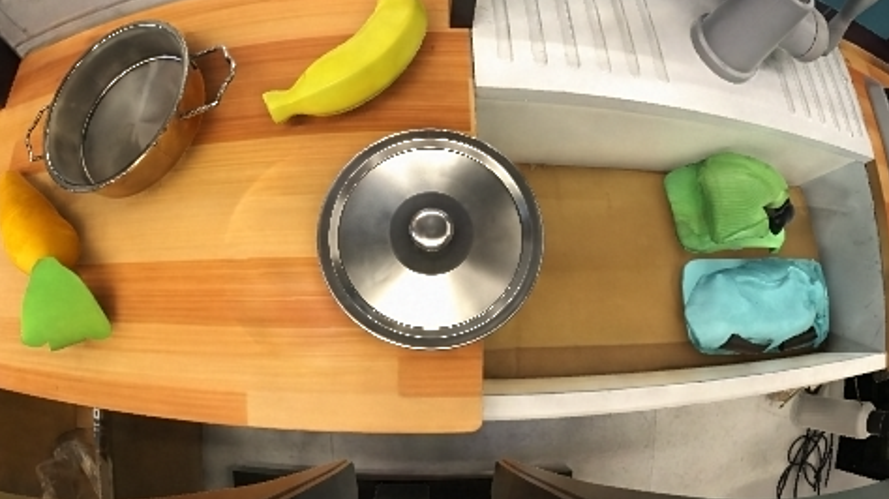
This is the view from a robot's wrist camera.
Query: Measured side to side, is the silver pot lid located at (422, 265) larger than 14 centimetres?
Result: No
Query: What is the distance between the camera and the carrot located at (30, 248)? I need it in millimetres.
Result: About 154 millimetres.
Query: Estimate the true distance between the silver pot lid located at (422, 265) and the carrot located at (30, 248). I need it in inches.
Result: Best guess: 7.7 inches.
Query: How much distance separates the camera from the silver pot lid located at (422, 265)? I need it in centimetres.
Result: Approximately 18.4 centimetres.
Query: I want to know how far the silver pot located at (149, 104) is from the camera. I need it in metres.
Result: Somewhere near 0.196 metres.
